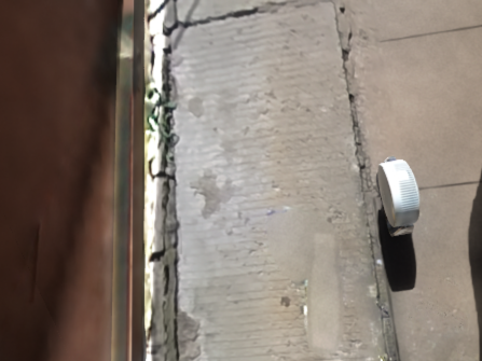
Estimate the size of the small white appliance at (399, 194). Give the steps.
True size ≈ 20.6 cm
Opposite edges: (390, 156), (409, 232)
Size in the image = √((409 − 390)² + (232 − 156)²) = 78 px
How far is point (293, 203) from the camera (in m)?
1.353
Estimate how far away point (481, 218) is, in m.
1.261
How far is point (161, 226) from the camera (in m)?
1.376
